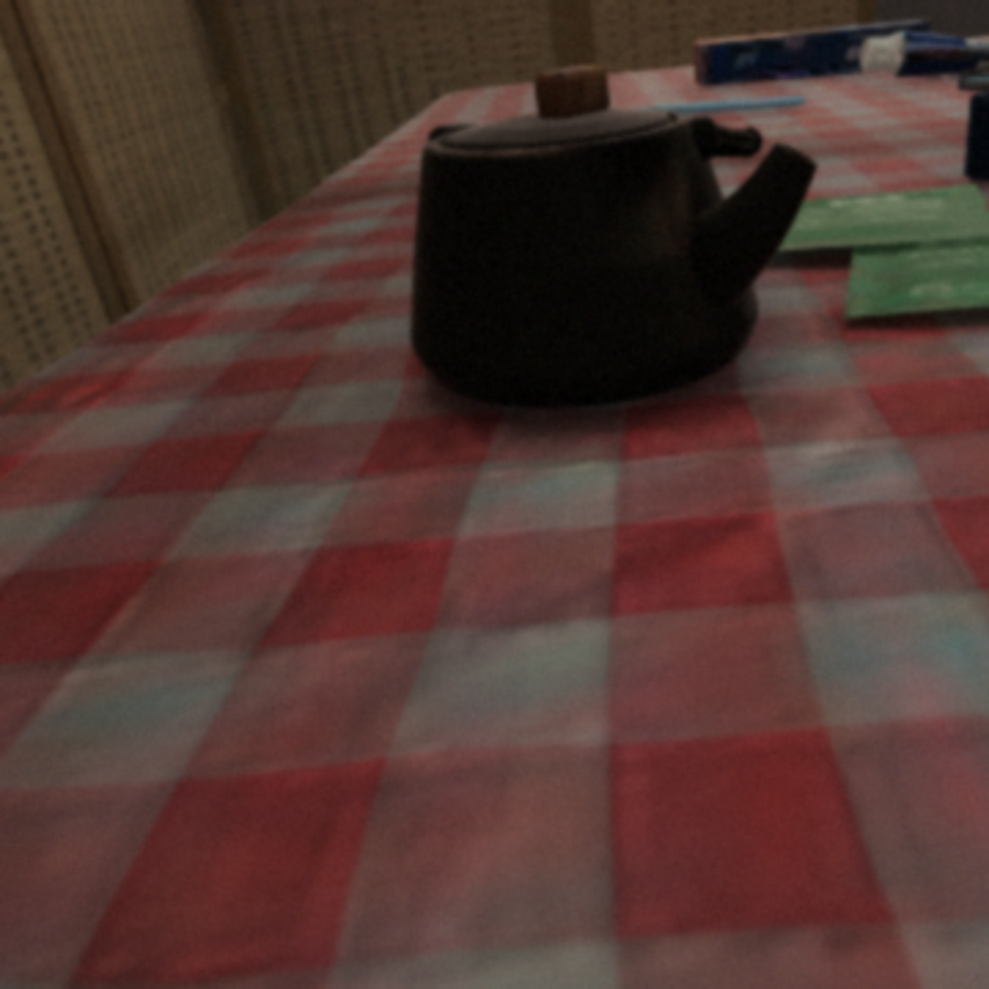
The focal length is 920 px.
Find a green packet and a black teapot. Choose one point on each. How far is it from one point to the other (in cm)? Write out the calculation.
Green packet: at (894, 270), depth: about 29.4 cm
Black teapot: at (624, 232), depth: about 21.1 cm
Difference in the image plane: about 8.7 cm
Depth difference = 29.4 - 21.1 = 8.3 cm
Total distance = sqrt(difference in the image plane^2 + depth difference^2) = sqrt(8.7^2 + 8.3^2) = 12.0 cm
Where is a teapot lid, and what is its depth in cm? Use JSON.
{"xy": [586, 89], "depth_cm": 23.2}
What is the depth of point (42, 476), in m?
0.227
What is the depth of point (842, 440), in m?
0.204
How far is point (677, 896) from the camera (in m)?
0.106
